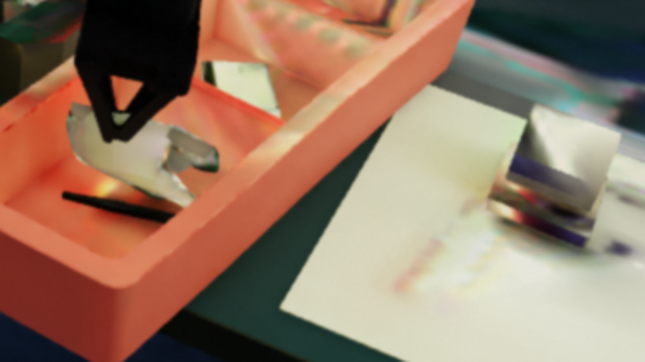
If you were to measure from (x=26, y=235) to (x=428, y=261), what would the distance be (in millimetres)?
293

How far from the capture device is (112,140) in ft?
2.256

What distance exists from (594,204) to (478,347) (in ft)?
0.596

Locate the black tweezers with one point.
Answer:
(159, 216)

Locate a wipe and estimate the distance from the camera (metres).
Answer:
(162,150), 0.701 metres

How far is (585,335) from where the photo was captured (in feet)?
2.449

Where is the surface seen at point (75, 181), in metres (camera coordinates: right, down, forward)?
(-0.169, 0.000, 0.739)

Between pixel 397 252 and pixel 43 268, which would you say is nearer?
pixel 43 268

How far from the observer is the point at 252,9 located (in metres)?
0.875

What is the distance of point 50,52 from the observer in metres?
0.791

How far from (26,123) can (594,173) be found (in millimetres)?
396

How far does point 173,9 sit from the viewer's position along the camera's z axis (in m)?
0.611

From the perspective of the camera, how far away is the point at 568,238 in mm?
814

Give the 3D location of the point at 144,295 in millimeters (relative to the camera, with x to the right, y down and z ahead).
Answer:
(-103, 66, 621)

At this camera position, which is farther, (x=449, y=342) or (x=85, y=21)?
(x=449, y=342)

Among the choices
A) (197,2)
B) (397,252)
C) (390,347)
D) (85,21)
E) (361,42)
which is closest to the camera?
(85,21)

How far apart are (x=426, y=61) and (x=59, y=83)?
316 mm

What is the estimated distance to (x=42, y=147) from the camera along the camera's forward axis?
725mm

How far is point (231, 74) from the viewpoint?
2.760 ft
